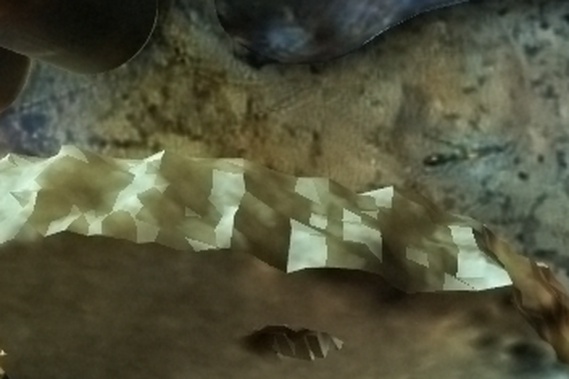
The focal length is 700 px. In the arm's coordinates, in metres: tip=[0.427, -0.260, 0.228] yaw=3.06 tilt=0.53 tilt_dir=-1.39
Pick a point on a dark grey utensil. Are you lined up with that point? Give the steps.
Dark grey utensil: at (294, 2)
Going straight down, the gripper lands at: (415, 270)
Offset right in the image ≈ -0.060 m
Offset up in the image ≈ 0.131 m
Image right, in the arm's axes = (cos(yaw), sin(yaw)) = (cos(3.06), sin(3.06)) = (-0.997, 0.082)
Image up, in the arm's axes = (-sin(yaw), cos(yaw)) = (-0.082, -0.997)
Move = offset right · image right + offset up · image up = -0.060 · (-0.997, 0.082) + 0.131 · (-0.082, -0.997) = (0.049, -0.136) m
Goal = tip + move = (0.427, -0.260) + (0.049, -0.136) = (0.476, -0.396) m
Distance to move = √(0.049² + (-0.136)²) = 0.145 m
Lined up (within 0.02 m)? 0.145 ≥ 0.02, so no
